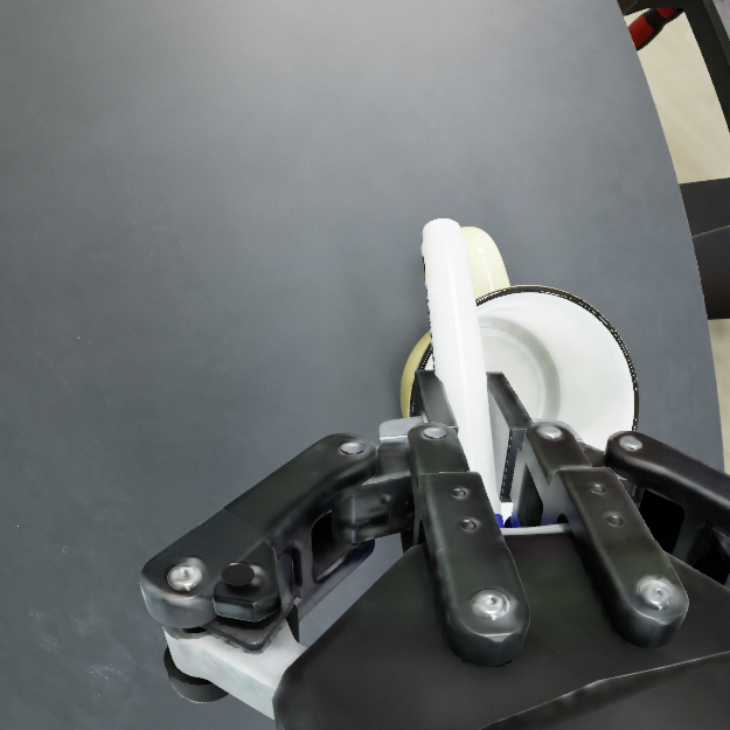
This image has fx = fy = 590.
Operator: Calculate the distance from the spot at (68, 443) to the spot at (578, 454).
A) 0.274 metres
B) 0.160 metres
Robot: A)
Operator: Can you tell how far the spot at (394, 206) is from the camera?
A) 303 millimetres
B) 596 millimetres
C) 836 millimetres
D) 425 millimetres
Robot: A)
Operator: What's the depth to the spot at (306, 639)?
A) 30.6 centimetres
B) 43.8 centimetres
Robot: A)
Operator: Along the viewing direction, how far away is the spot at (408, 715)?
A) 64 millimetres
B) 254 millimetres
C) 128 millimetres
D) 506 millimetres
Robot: A)
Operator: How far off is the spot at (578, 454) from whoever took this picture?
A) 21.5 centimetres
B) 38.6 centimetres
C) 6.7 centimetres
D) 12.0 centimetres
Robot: D)
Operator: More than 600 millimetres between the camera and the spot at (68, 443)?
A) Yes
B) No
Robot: B)
